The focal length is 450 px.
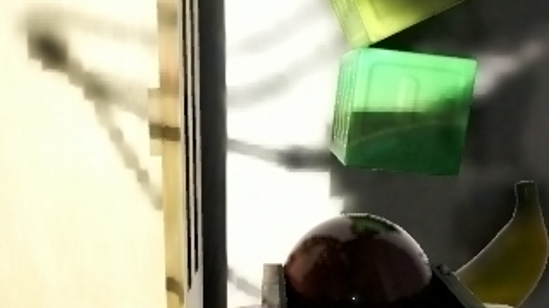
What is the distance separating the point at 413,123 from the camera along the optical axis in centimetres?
19.7

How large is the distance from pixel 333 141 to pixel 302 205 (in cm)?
4.3

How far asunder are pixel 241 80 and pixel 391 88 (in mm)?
87

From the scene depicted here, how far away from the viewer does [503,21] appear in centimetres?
24.3

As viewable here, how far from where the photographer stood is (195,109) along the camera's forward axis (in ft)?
0.766

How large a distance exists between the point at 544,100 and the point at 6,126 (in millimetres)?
296

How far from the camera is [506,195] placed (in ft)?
0.845

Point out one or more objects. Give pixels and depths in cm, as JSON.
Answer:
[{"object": "yellow banana toy", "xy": [513, 271], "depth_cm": 23.1}]

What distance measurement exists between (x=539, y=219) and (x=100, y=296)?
0.821ft

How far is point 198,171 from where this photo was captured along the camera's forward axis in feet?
0.806

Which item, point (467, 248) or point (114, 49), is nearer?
point (114, 49)

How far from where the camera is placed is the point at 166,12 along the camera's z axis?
7.42 inches

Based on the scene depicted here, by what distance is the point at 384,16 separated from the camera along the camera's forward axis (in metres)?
0.191

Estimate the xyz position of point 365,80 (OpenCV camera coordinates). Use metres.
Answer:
(0.040, -0.032, 0.193)

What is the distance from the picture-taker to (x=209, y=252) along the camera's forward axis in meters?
0.261

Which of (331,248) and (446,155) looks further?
(446,155)

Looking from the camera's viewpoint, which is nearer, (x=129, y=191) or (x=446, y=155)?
(x=446, y=155)

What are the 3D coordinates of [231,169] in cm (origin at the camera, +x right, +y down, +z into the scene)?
(-2.4, 0.9, 25.4)
